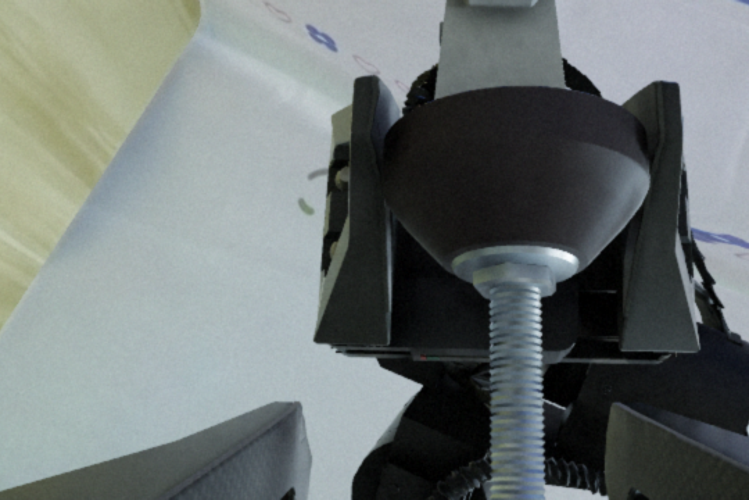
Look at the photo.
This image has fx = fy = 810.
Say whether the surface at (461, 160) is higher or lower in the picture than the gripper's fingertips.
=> Higher.
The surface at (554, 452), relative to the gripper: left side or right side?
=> Right.
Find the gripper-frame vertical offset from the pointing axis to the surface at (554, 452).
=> 10.8 centimetres down.
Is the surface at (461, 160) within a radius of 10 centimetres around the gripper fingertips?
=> Yes.
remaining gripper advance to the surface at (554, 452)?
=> Roughly 16.8 centimetres.
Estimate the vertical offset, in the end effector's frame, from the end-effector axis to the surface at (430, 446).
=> 10.0 centimetres down.
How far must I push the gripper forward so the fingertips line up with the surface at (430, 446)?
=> Roughly 15.9 centimetres.
